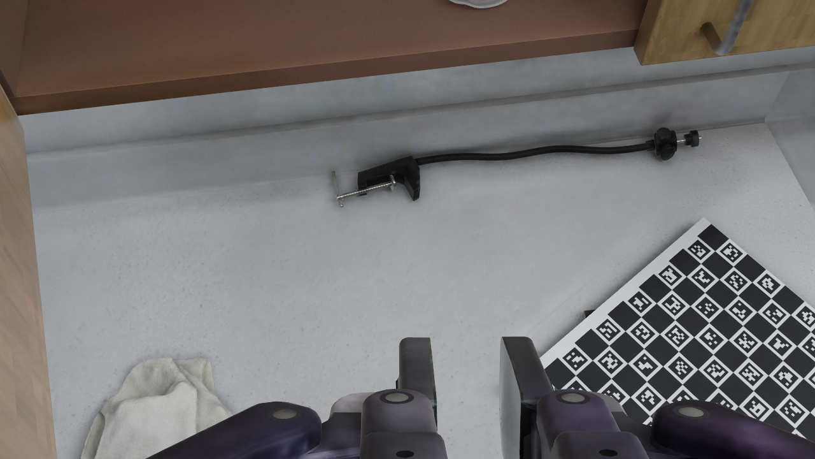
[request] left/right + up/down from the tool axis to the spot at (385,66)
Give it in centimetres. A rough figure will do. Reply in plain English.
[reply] 3cm to the left and 8cm up in the end effector's frame.
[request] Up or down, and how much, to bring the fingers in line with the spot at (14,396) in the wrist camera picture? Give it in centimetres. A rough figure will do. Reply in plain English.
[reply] Looks like 8cm down.
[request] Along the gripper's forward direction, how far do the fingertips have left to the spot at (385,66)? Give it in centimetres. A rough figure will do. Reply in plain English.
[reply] 44cm ahead.
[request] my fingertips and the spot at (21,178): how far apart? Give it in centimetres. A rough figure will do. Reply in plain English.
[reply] Estimated at 43cm.
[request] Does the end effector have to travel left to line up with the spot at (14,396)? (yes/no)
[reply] yes
